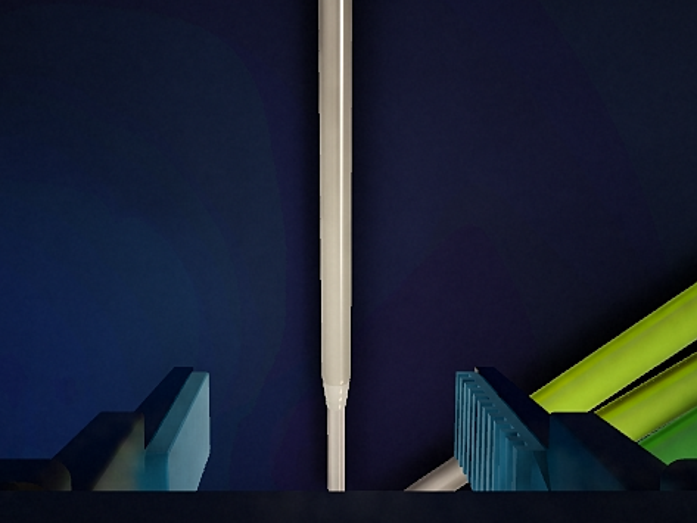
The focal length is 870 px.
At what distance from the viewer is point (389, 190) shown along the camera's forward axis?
228 mm

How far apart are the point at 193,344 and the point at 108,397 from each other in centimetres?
3.0

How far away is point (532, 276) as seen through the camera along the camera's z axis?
0.775 ft

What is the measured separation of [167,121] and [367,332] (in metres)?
0.078

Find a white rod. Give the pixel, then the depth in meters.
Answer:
(332, 120), 0.214 meters

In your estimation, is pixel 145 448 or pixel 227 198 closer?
pixel 145 448

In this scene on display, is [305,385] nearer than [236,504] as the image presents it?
No

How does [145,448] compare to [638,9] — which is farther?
[638,9]

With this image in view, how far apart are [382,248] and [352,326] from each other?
2.4 centimetres

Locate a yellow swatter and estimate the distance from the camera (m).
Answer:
[621,351], 0.233 m

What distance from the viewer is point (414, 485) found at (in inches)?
9.71

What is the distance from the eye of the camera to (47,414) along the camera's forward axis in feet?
0.799

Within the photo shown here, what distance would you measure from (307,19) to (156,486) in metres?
0.136

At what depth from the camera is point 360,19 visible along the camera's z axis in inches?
8.44

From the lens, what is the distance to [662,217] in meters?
0.233

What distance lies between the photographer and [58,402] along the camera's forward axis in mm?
243

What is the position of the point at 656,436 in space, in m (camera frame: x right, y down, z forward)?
(0.080, 0.046, 0.231)

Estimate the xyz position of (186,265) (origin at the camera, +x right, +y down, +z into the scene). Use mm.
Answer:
(-44, 1, 232)

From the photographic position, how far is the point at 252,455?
250 mm
